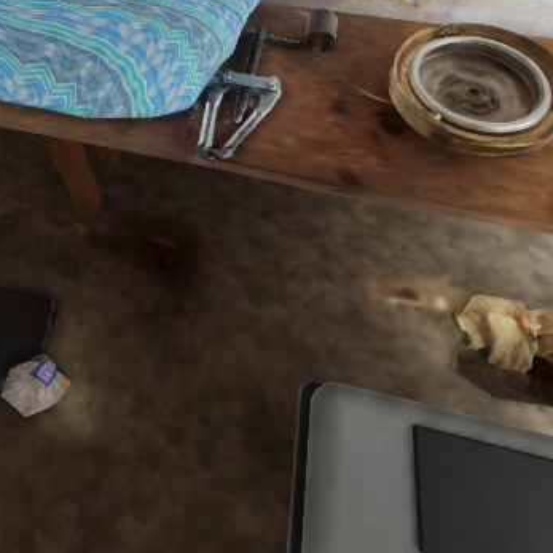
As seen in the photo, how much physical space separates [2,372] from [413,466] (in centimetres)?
75.3

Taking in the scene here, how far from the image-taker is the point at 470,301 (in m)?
1.10

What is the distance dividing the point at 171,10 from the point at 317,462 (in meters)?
0.69

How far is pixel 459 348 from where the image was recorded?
1.08 metres

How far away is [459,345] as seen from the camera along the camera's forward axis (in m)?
1.08

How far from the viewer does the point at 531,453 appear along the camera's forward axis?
826mm

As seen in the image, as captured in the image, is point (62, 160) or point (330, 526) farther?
point (62, 160)

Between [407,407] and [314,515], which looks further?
[407,407]

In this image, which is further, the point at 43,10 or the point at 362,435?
the point at 362,435

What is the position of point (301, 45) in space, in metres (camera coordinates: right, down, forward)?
(0.036, -0.365, 0.644)

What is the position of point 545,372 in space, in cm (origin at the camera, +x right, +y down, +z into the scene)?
(48.4, 14.3, 108.8)

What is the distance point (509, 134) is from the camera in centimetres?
58.5

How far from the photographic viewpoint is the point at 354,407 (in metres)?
0.80

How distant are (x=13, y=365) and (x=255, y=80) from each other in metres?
0.76

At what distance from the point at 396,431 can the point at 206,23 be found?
2.156 ft

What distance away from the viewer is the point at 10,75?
0.53m

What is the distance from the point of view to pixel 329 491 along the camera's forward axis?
0.76 meters
